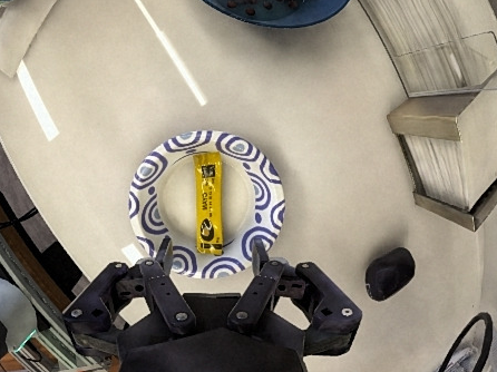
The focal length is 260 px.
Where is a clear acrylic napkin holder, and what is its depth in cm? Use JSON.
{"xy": [477, 57], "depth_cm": 13.6}
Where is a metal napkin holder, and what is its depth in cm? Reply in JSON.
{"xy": [403, 121], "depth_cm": 23.9}
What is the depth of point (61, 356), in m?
0.424
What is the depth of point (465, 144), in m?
0.178
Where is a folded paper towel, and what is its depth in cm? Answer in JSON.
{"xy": [5, 37], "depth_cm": 23.7}
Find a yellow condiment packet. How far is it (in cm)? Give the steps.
Position in the image: (205, 225)
Opposite edges: (196, 204), (221, 203)
Apparent size = √((221 - 196)² + (204 - 203)²) = 25 px
Physical size ≈ 2.5 cm
Depth = focal length × physical size / apparent size = 260 × 2.5 / 25 = 26.0 cm
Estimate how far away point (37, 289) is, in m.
0.423
